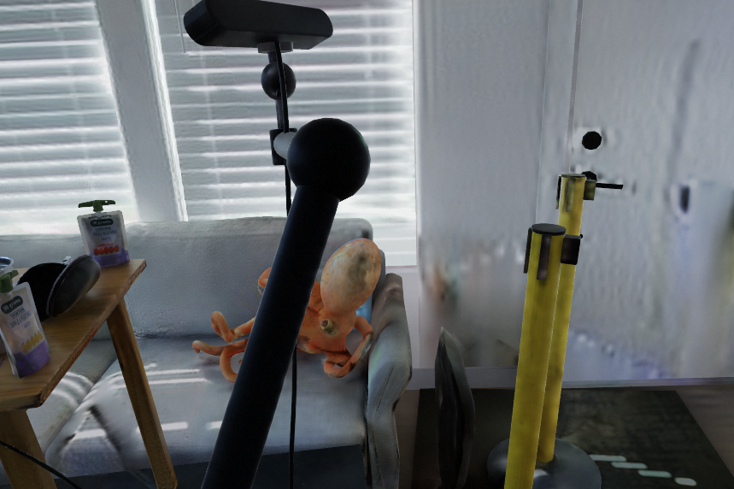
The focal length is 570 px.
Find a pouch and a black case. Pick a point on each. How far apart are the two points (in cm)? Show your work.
Pouch: at (108, 239), depth ≈ 110.6 cm
Black case: at (74, 279), depth ≈ 89.2 cm
Difference in the image plane ≈ 8.3 cm
Depth difference = 110.6 - 89.2 = 21.4 cm
Total distance = √(difference in the image plane² + depth difference²) = √(8.3² + 21.4²) = 23.0 cm
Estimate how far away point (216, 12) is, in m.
0.451
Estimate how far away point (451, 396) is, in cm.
160.4
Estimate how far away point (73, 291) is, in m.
0.884
